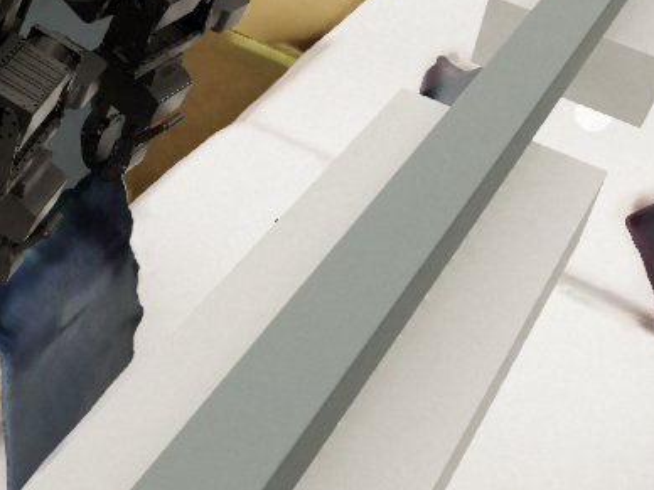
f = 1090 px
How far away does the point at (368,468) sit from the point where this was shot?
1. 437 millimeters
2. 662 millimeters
1
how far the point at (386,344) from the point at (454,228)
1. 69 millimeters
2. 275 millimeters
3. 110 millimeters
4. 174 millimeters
1
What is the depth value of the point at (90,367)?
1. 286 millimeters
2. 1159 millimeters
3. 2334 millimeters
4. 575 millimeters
2
